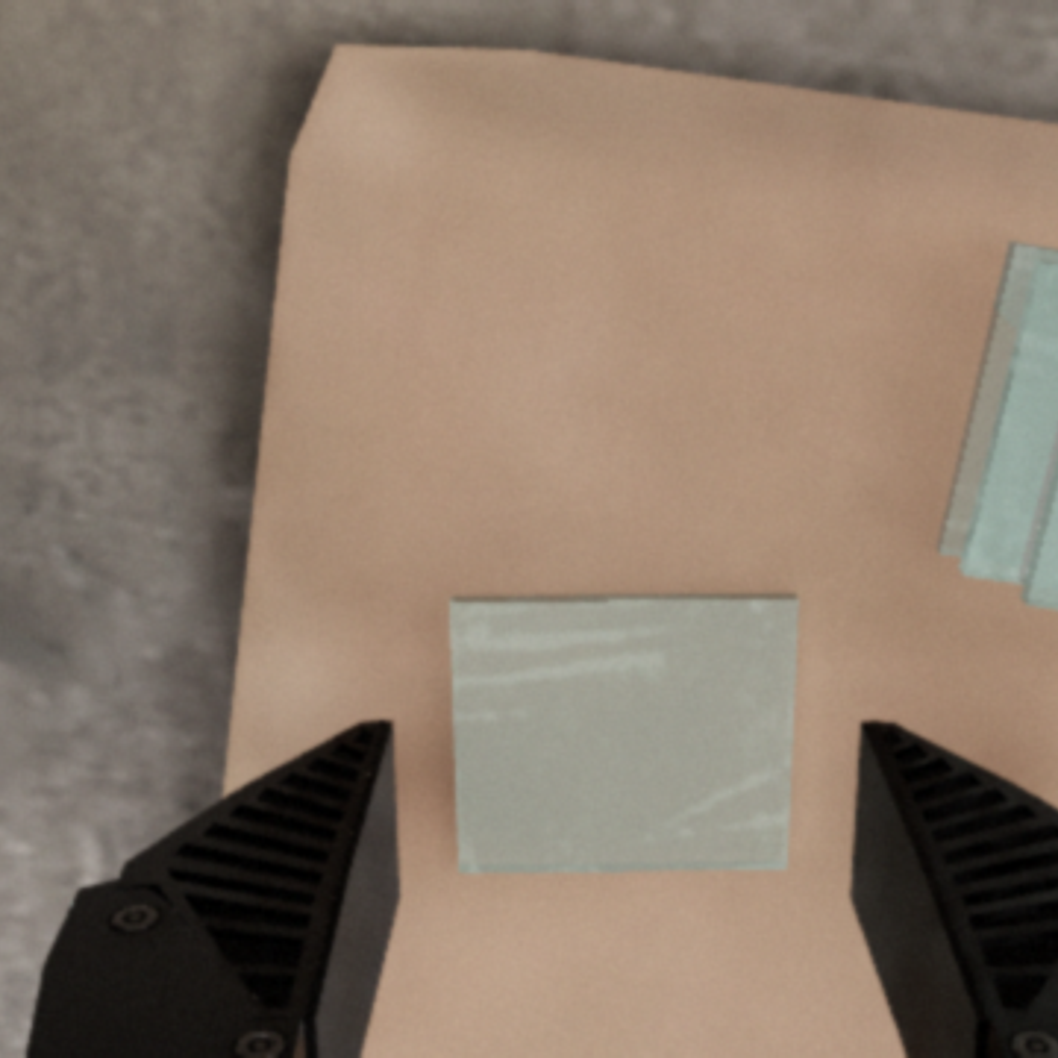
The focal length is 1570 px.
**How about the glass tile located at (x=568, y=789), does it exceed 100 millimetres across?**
no

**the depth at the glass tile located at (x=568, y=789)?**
235 millimetres

